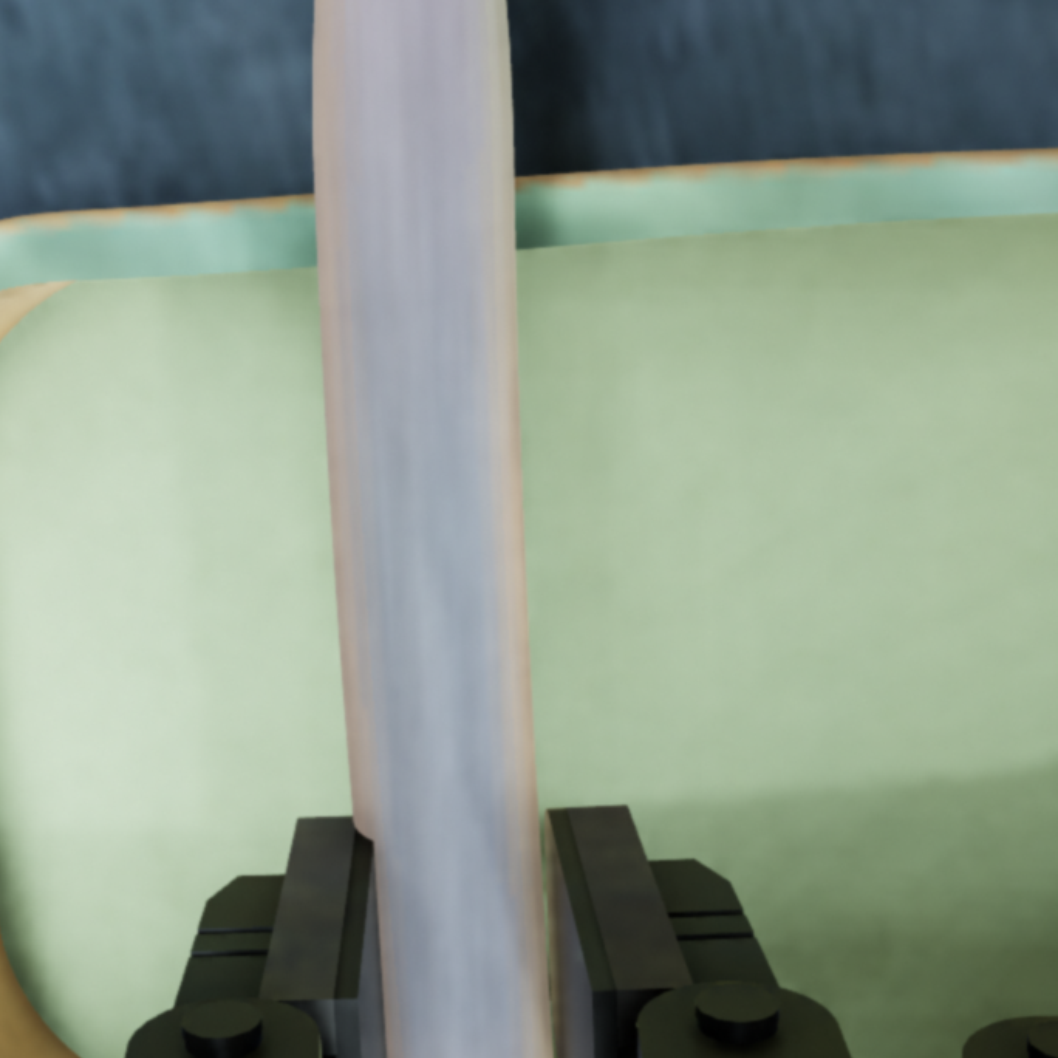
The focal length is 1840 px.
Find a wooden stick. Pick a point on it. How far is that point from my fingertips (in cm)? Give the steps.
Where the fingertips would meet: pixel (469, 953), depth ≈ 15.1 cm
Wooden stick: pixel (424, 699), depth ≈ 14.2 cm
Forward = object depth - fingertip depth = 14.2 - 15.1 = -0.9 cm
Right of the fingertips ≈ -0.4 cm
Down from the fingertips ≈ -2.2 cm
Straight-line distance = √(forward² + right² + down²) = √((-0.9)² + (-0.4)² + (-2.2)²) = 2.4 cm
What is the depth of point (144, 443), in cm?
21.7
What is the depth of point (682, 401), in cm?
21.3
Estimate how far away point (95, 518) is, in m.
0.220
